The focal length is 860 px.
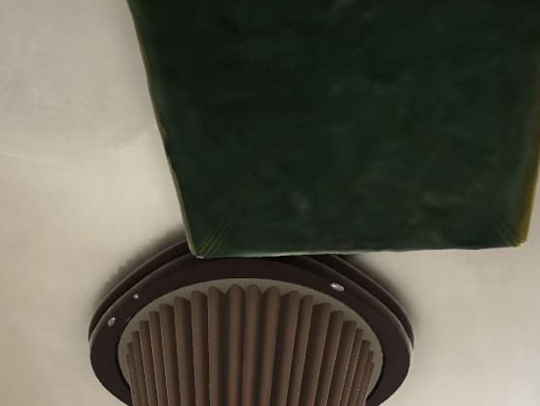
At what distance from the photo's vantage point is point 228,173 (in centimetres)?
18.6

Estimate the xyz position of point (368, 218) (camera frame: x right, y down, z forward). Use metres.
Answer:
(0.022, 0.004, 0.194)

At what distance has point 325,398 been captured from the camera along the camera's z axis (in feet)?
0.715

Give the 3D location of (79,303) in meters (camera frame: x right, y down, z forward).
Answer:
(-0.056, 0.030, 0.256)

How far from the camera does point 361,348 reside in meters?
0.239

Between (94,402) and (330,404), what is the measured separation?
10.3cm

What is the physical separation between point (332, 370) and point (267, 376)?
19 millimetres

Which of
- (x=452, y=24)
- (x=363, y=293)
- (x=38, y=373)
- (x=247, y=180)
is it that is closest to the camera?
(x=452, y=24)

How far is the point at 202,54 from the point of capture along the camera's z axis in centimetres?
16.5

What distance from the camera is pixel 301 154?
0.181m

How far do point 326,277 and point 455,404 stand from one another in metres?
0.091

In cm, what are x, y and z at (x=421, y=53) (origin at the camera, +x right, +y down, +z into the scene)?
(2.9, -2.8, 16.3)

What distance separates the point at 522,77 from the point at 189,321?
10.9 centimetres

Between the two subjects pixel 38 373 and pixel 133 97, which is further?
pixel 38 373

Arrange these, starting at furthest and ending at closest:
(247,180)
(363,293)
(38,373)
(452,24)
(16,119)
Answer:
(38,373)
(363,293)
(16,119)
(247,180)
(452,24)

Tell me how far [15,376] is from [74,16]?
138 millimetres

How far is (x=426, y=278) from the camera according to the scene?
24.3 centimetres

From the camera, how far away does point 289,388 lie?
216 millimetres

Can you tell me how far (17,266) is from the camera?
0.807 feet

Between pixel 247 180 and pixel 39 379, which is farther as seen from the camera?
pixel 39 379

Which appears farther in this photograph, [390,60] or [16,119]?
[16,119]

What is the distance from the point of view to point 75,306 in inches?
10.11

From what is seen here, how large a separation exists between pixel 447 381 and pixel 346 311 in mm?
64
